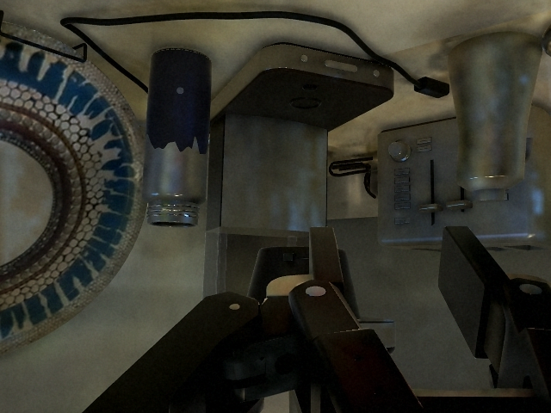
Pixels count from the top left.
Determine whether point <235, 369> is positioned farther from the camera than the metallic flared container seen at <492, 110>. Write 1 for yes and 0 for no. 0
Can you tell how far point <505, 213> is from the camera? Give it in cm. 76.2 cm
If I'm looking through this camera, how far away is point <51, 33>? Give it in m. 0.595 m
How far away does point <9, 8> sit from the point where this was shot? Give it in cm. 54.3 cm
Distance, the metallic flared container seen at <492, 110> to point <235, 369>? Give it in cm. 52.2 cm
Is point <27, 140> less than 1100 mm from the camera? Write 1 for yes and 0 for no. 1
